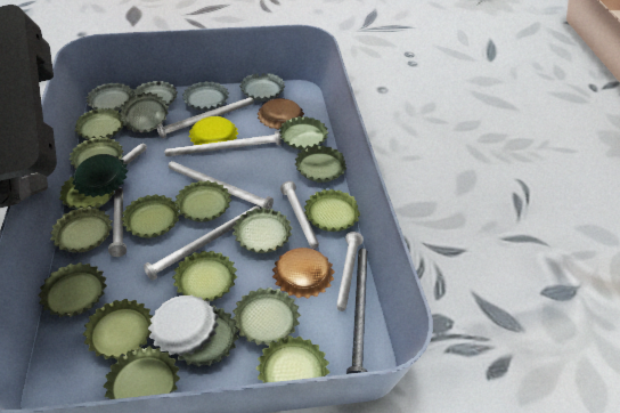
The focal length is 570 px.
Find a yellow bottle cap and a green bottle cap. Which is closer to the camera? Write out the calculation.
Yellow bottle cap: at (202, 131), depth ~ 36.6 cm
Green bottle cap: at (192, 276), depth ~ 29.1 cm
Compare the depths: 29.1 < 36.6
Closer: green bottle cap
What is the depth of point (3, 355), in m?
0.240
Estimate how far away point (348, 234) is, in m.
0.304
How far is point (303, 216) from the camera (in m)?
0.316
